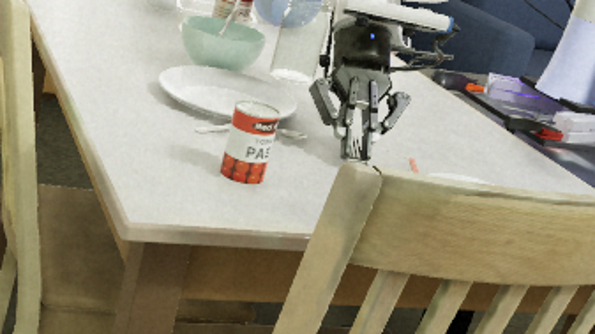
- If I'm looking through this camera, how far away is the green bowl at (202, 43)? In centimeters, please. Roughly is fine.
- 143 cm
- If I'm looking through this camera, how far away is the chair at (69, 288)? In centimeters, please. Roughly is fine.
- 132 cm
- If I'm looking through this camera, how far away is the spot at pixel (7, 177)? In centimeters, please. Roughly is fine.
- 133 cm
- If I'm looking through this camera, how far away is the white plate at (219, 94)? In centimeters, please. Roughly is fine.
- 137 cm
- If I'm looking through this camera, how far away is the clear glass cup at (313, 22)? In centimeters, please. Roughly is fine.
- 151 cm
